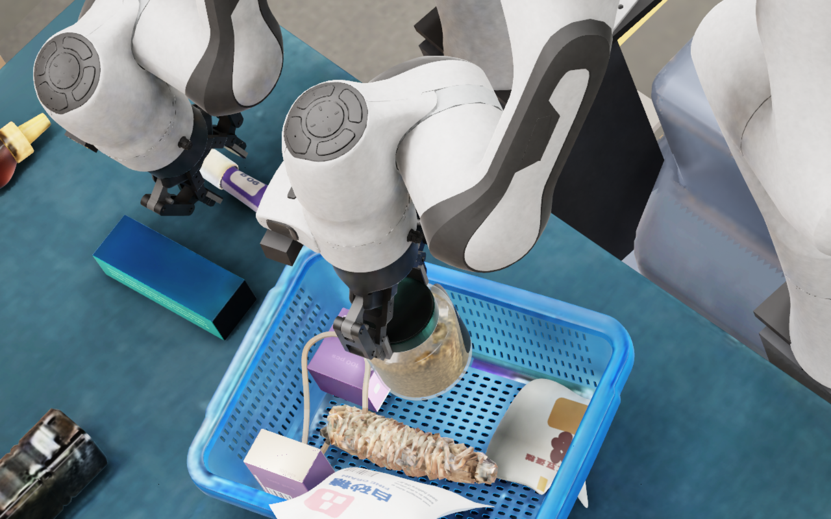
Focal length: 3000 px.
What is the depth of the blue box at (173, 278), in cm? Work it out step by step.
Actual size ≈ 6.2 cm
Endpoints: (159, 304), (190, 249)
Size in pixels = √((190 − 159)² + (304 − 249)²) = 63 px
Distance = focal length × actual size / size in pixels = 3000 × 6.2 / 63 = 295.2 cm
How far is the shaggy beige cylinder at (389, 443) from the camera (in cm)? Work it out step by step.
Actual size ≈ 16.5 cm
Endpoints: (327, 424), (496, 477)
Size in pixels = √((496 − 327)² + (477 − 424)²) = 177 px
Distance = focal length × actual size / size in pixels = 3000 × 16.5 / 177 = 279.7 cm
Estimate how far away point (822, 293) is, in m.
2.534
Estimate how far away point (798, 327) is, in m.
2.635
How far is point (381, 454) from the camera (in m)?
2.706
